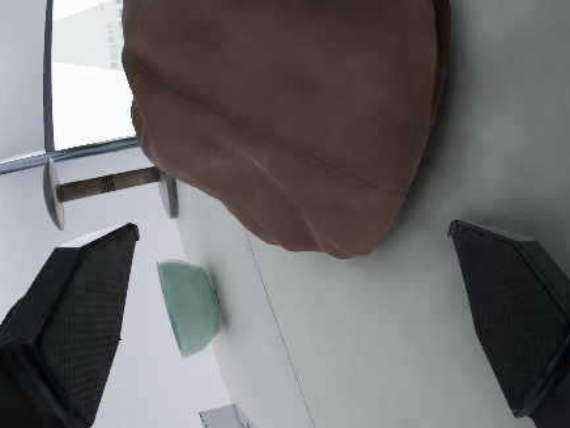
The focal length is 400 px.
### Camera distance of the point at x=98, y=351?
7.2 centimetres

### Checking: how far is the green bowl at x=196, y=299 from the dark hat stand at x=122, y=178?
29.8 centimetres

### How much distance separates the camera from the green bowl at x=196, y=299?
45.0 centimetres

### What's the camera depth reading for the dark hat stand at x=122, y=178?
63.7 centimetres

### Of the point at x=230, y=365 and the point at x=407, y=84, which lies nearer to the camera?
the point at x=407, y=84

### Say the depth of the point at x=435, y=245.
12.5 centimetres

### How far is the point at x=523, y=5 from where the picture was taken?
7.4 centimetres

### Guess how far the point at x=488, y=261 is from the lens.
8.4 centimetres

